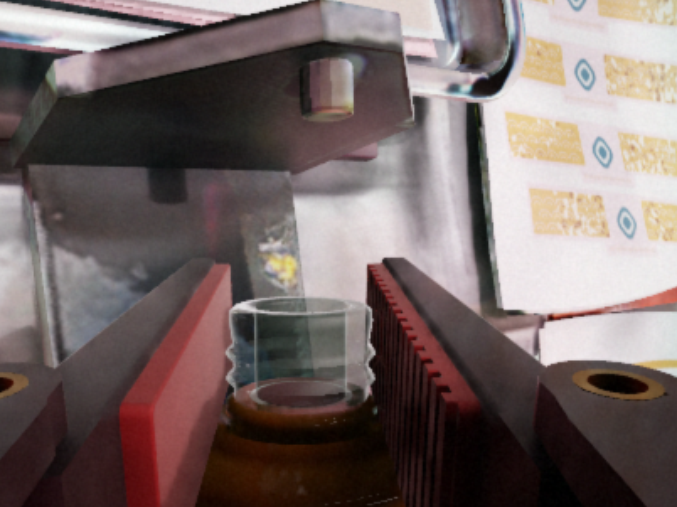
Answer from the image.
### Estimate, in the real 3D scene, the distance from the spot at (216, 266) to the printed label sheet at (622, 21). No need to be exact.
About 40 centimetres, straight-line.

### Depth reading at the spot at (9, 186)? No need to be exact.
Depth: 22 centimetres.

### How far is the spot at (423, 430) from me, looking through this camera? No need to be exact.
I'd estimate 7 centimetres.

### Tell me how far into the scene the printed label sheet at (622, 21) sits, measured from the camera. No need to be exact.
Around 44 centimetres.

### Out of the spot at (81, 159) and the spot at (216, 266), which is closer in?
I'd say the spot at (216, 266).

